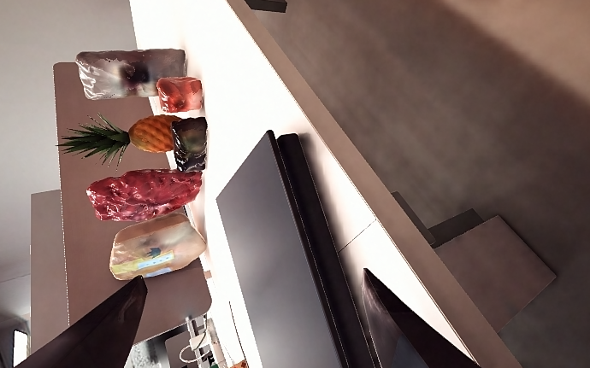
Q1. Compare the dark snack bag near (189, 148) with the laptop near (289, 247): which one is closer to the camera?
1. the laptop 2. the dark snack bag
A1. 1

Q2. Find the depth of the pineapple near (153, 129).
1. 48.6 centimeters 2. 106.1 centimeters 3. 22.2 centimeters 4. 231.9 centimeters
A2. 1

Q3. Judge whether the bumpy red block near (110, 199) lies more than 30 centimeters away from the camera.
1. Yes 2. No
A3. 1

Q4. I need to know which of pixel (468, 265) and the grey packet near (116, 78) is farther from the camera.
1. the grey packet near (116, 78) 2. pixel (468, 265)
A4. 2

